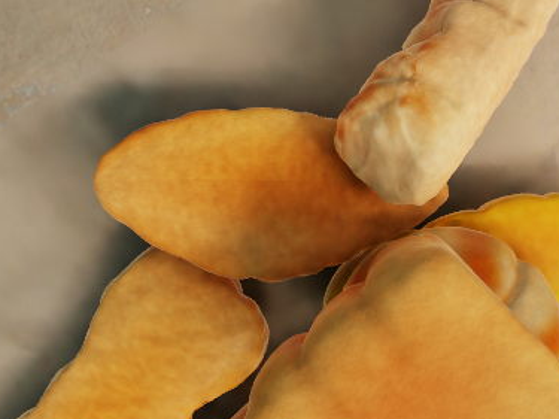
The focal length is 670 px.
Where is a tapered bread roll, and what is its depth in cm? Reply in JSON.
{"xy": [225, 166], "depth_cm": 25.4}
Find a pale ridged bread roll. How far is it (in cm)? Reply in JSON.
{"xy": [374, 133], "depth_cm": 22.4}
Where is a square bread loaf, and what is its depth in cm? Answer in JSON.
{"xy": [425, 395], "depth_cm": 19.0}
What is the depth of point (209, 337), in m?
0.28
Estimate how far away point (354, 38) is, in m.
0.29
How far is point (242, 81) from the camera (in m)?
0.29
